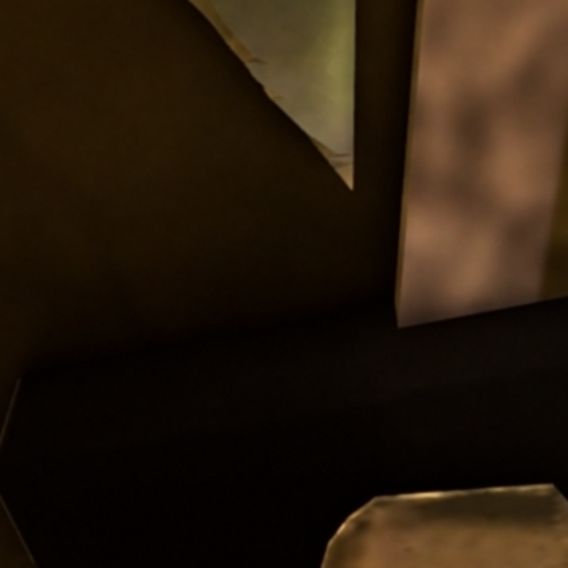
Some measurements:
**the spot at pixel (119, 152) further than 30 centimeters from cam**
no

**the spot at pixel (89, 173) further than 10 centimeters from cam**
yes

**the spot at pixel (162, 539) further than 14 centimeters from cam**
yes

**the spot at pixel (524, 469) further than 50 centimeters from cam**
no

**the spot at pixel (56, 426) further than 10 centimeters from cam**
yes

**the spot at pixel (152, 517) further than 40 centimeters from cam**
no

